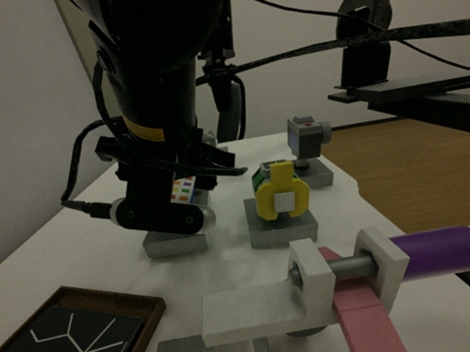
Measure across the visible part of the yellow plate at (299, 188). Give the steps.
Actual size ≈ 5.7 cm
Opposite edges: (255, 193), (309, 186)
Size in pixels = sqrt((309 - 255)^2 + (193 - 186)^2) = 54 px
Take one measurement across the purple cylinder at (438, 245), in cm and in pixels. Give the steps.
Actual size ≈ 1.7 cm
Opposite edges: (436, 228), (444, 275)
Size in pixels = sqrt((444 - 436)^2 + (275 - 228)^2) = 48 px
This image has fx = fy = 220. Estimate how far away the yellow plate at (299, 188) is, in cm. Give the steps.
Depth = focal length * actual size / size in pixels = 220 * 5.7 / 54 = 23.2 cm
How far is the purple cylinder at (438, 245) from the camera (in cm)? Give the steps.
Depth = focal length * actual size / size in pixels = 220 * 1.7 / 48 = 7.8 cm
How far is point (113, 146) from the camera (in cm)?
22.6
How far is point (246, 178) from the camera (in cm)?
46.6
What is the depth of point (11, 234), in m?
0.402
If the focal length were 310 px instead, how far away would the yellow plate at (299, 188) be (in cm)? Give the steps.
Depth = focal length * actual size / size in pixels = 310 * 5.7 / 54 = 32.7 cm
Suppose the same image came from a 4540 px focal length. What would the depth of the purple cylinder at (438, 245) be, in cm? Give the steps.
Depth = focal length * actual size / size in pixels = 4540 * 1.7 / 48 = 160.8 cm
